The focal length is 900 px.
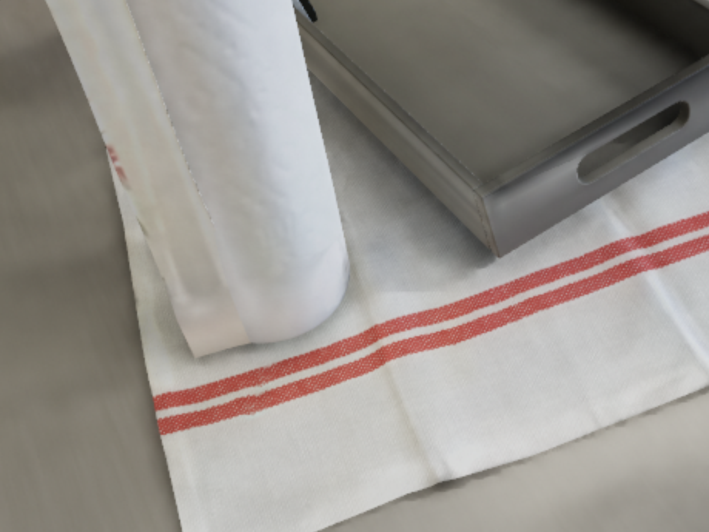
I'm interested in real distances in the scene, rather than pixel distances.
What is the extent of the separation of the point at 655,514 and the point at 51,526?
11.23 inches

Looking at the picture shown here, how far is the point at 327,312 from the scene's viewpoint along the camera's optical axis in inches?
19.24

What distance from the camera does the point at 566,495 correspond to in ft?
1.382

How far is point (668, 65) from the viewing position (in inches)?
21.77

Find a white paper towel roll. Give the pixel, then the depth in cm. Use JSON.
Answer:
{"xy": [196, 40], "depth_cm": 33.2}

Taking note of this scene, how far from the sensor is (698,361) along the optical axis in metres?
0.448

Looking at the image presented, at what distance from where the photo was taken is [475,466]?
43.0 centimetres

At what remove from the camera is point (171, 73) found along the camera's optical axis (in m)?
0.341

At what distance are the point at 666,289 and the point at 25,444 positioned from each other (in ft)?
1.133

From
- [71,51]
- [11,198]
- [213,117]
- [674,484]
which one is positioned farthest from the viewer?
[11,198]

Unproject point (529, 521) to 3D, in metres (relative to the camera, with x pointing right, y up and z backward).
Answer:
(0.079, -0.116, -0.416)

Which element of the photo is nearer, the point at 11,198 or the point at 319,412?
the point at 319,412

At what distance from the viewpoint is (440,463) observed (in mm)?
432

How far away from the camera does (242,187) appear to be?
1.290ft

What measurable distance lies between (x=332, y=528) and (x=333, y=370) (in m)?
0.083

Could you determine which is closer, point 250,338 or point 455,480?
point 455,480

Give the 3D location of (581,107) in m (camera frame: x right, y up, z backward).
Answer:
(0.136, 0.095, -0.540)

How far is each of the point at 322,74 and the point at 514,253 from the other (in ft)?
0.576
